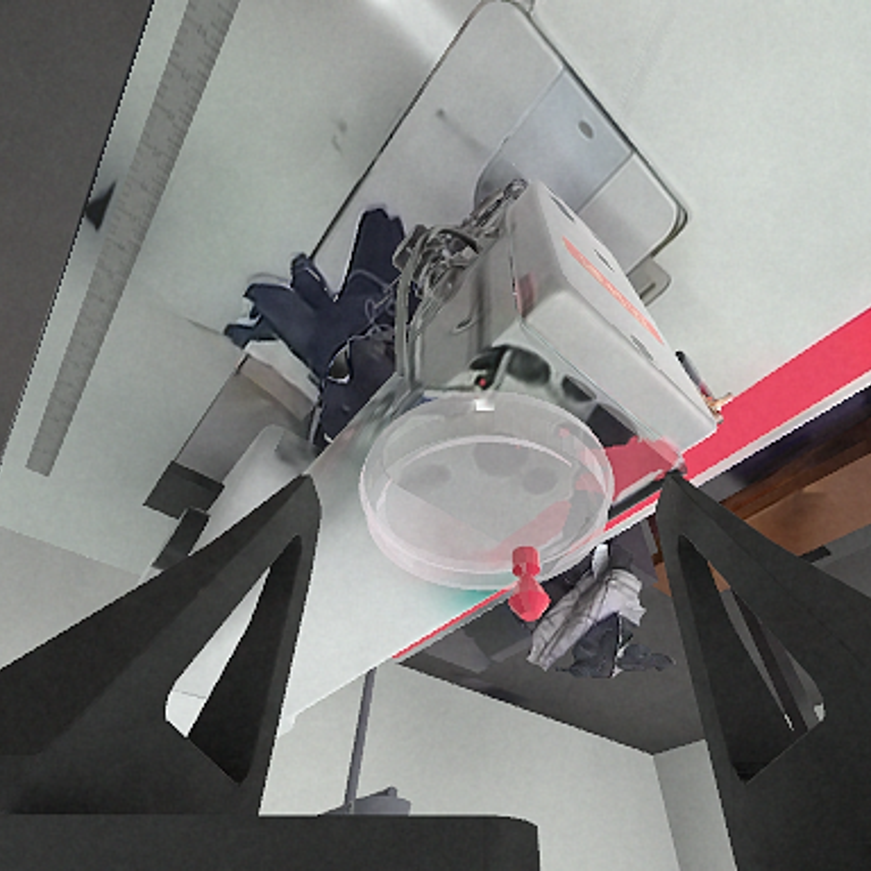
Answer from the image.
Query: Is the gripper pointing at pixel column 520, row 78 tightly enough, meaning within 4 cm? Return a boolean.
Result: False
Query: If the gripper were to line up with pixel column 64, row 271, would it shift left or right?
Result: Left
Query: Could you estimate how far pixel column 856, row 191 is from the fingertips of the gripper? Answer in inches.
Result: About 14.0 in
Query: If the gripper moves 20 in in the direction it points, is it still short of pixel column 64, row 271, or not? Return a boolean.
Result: False
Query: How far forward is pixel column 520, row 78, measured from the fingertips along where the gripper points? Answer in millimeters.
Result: About 255 mm
